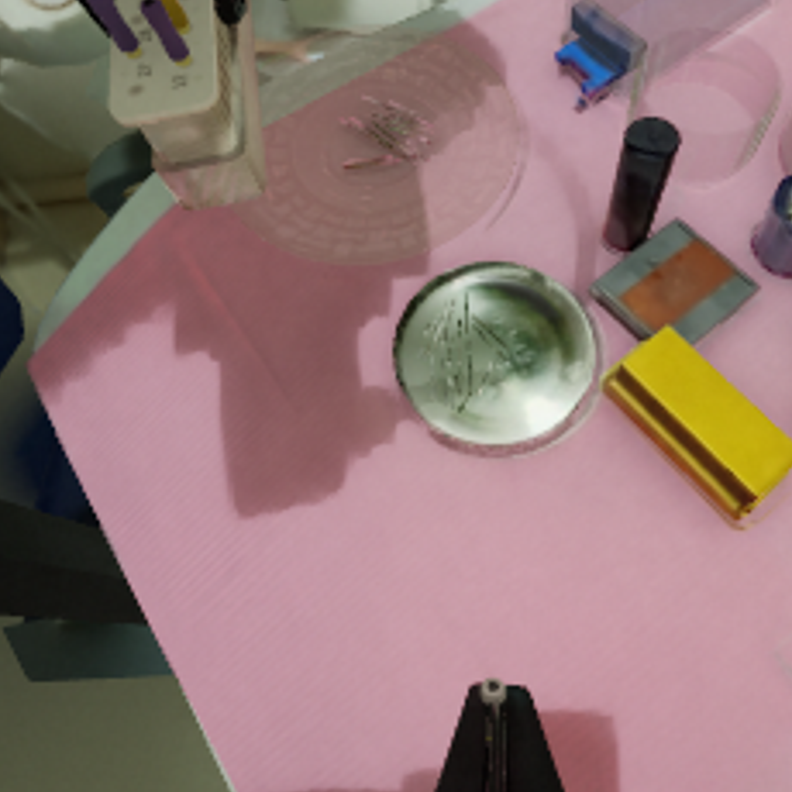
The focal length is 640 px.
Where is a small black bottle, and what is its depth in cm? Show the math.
Pixel: (631, 211)
Edge pixels: (616, 247), (659, 117)
Apparent size = sqrt((659 - 616)^2 + (247 - 117)^2) = 137 px
Real size ≈ 5.1 cm
Depth = focal length * real size / apparent size = 640 * 5.1 / 137 = 23.8 cm
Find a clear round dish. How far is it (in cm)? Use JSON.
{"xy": [328, 70], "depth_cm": 29.2}
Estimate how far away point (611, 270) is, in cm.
24.7
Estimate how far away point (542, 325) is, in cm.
24.4
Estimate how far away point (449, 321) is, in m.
0.244
